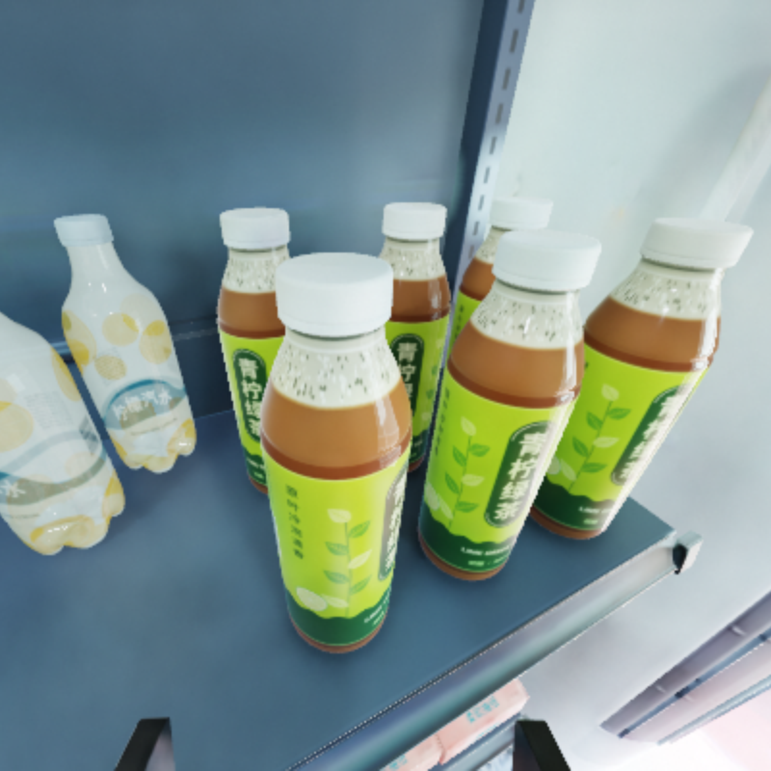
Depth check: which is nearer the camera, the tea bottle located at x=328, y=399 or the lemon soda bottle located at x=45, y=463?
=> The tea bottle
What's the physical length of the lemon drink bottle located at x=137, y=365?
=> 0.192 meters
